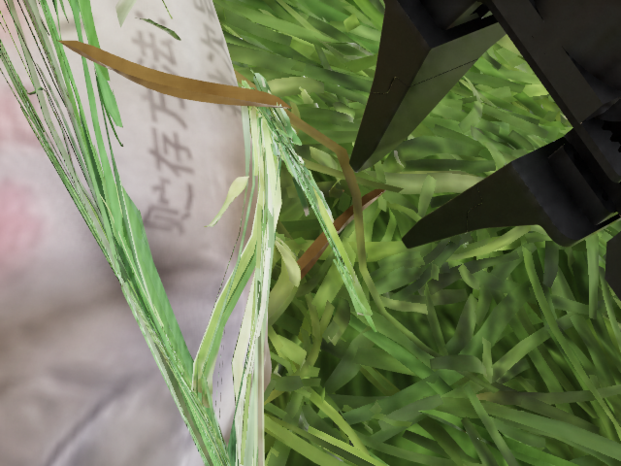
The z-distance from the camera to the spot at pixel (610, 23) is 26.0 in.
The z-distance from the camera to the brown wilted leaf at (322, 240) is 30.0 in.
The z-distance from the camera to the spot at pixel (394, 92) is 28.4 in.
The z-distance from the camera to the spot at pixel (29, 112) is 23.3 in.
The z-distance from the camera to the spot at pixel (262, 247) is 22.9 in.
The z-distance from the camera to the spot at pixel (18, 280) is 23.1 in.
